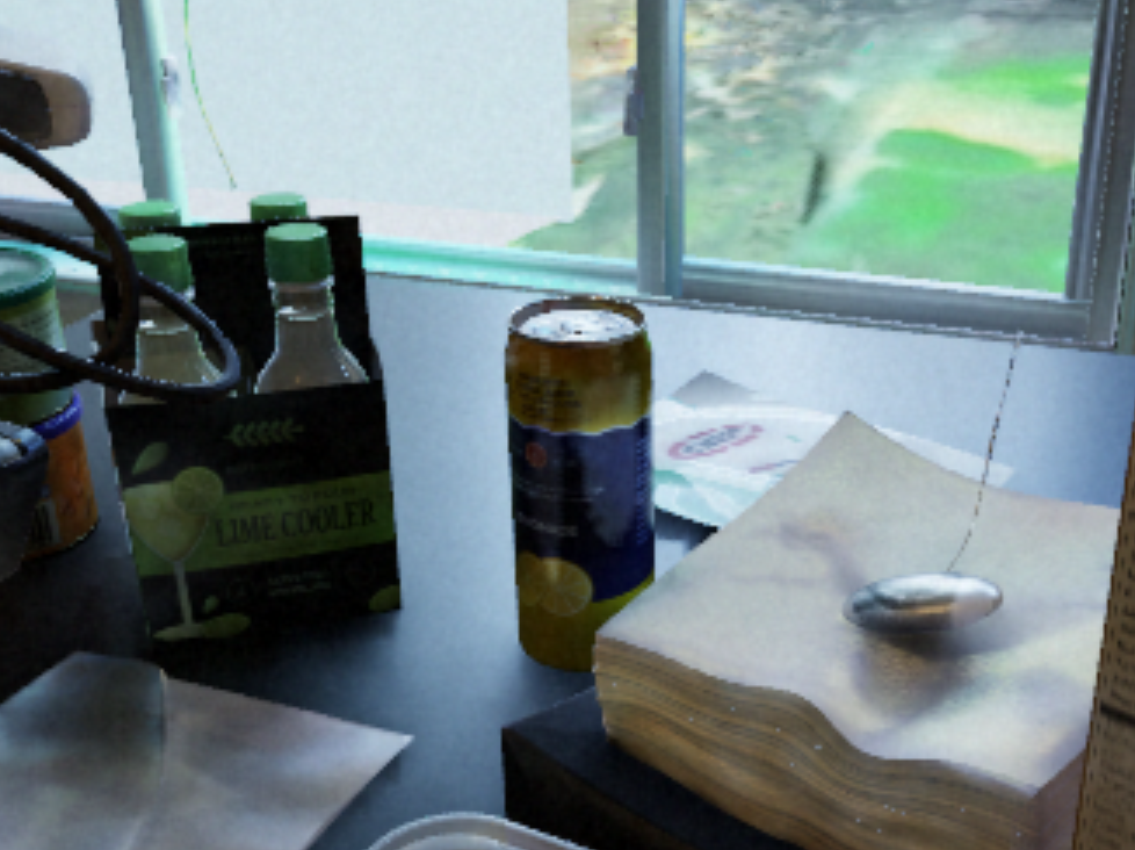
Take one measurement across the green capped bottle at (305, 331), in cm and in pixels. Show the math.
Real size ~ 4.2 cm
Edges: (300, 282), (311, 386)
Size in the image = sqrt((311 - 300)**2 + (386 - 282)**2) = 105 px
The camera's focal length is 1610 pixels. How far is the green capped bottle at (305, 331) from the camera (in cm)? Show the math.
Distance from the camera = focal length * real size / size in the image = 1610 * 4.2 / 105 = 64.4 cm
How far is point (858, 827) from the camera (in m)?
0.488
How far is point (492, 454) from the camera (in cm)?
85.6
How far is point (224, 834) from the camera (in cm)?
55.9
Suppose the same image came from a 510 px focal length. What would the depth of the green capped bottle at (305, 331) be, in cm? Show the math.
Distance from the camera = focal length * real size / size in the image = 510 * 4.2 / 105 = 20.4 cm
